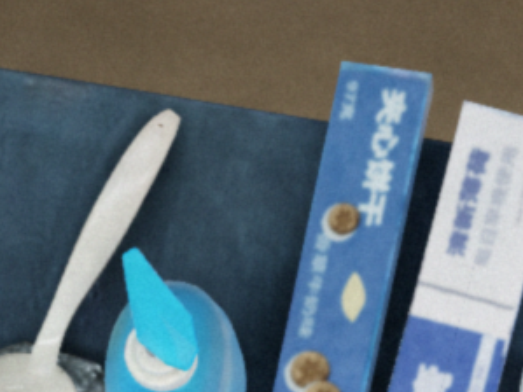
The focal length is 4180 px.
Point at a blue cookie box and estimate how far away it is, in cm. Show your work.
Pixel: (376, 111)
Endpoints: (295, 283), (388, 301)
Size in pixels = sqrt((388 - 295)^2 + (301 - 283)^2) = 95 px
True size ≈ 5.0 cm
Depth = focal length * true size / size in pixels = 4180 * 5.0 / 95 = 220.0 cm
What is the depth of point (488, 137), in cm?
225.8
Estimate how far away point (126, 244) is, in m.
2.30
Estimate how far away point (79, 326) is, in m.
2.29
